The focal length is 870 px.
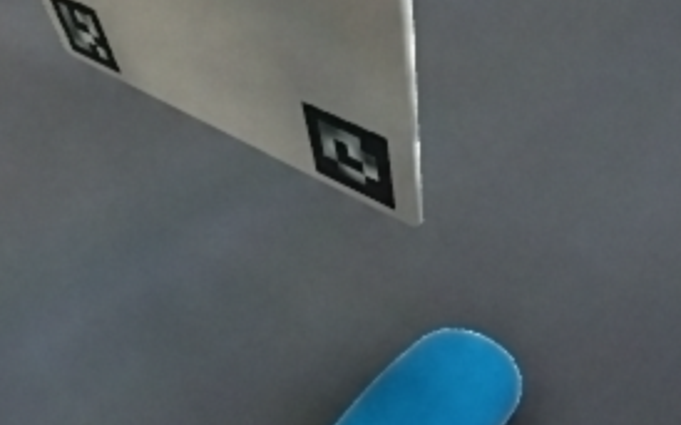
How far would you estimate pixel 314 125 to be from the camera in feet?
0.587

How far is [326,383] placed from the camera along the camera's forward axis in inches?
8.64

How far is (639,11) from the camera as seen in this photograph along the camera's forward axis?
330 mm

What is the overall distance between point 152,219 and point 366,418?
0.106m

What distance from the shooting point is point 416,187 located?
0.564 ft

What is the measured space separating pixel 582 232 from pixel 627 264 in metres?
0.015

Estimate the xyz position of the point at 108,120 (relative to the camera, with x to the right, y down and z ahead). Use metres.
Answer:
(-0.081, -0.032, 0.296)

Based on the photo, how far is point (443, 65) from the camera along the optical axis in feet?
1.023

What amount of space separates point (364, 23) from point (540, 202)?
131mm

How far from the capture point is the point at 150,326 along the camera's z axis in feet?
0.762

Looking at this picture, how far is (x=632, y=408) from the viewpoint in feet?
0.705

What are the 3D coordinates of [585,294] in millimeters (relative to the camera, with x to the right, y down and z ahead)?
(62, 22, 239)

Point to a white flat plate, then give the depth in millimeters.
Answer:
(299, 50), 165 millimeters

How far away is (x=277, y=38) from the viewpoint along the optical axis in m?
0.167
